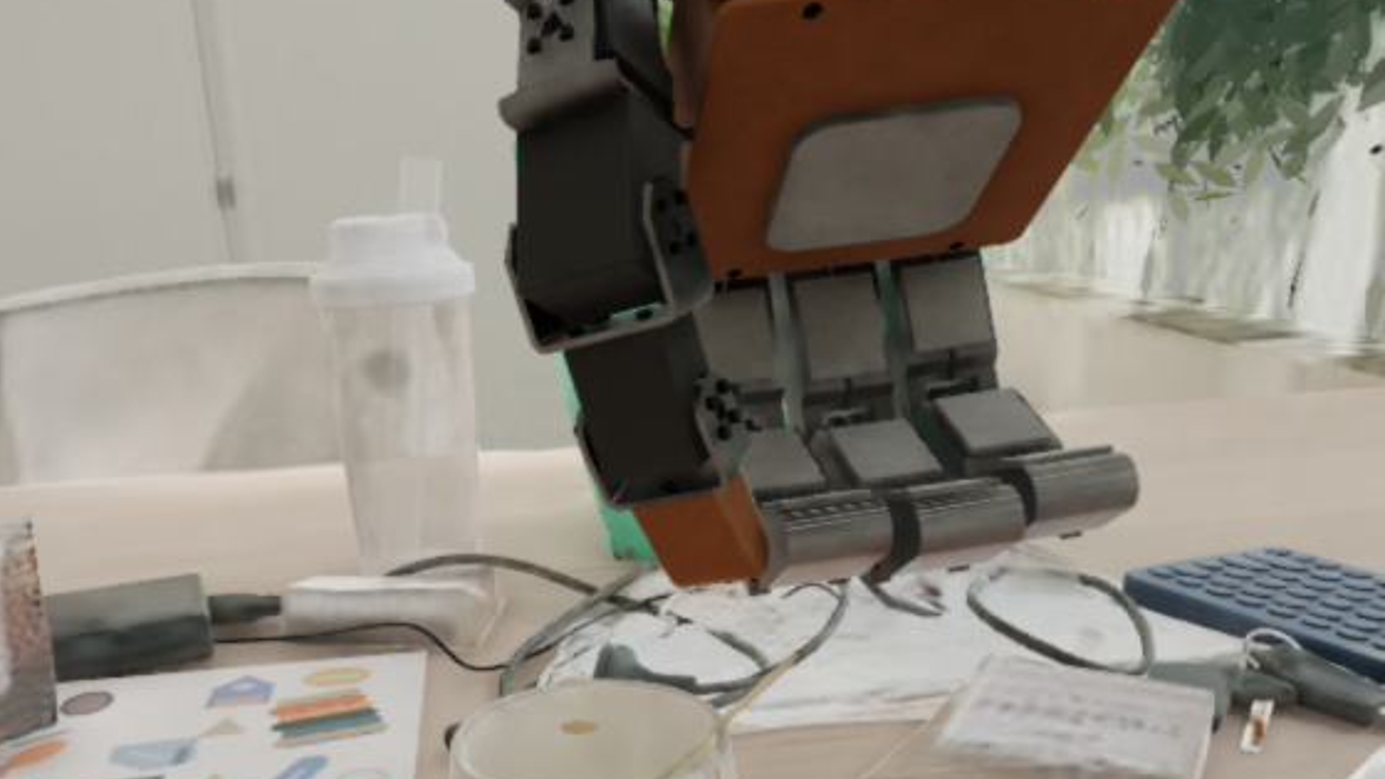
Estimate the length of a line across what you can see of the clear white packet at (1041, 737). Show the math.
True span ~ 10.1 cm
Edges: (927, 720), (1204, 762)
Span in the image = sqrt((1204 - 927)**2 + (762 - 720)**2) = 280 px
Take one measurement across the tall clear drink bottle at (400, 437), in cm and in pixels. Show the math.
True span ~ 7.7 cm
Edges: (341, 443), (476, 431)
Span in the image = sqrt((476 - 341)**2 + (443 - 431)**2) = 136 px
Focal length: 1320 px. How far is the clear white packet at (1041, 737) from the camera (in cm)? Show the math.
Depth = focal length * true span / span in the image = 1320 * 10.1 / 280 = 47.6 cm
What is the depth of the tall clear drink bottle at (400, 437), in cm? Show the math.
Depth = focal length * true span / span in the image = 1320 * 7.7 / 136 = 74.7 cm
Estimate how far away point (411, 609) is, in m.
0.67
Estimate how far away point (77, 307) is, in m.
1.17
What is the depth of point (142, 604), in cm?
68.7
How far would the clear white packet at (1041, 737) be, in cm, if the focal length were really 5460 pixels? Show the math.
Depth = focal length * true span / span in the image = 5460 * 10.1 / 280 = 196.9 cm
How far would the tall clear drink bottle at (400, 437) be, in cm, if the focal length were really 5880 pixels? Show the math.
Depth = focal length * true span / span in the image = 5880 * 7.7 / 136 = 332.9 cm
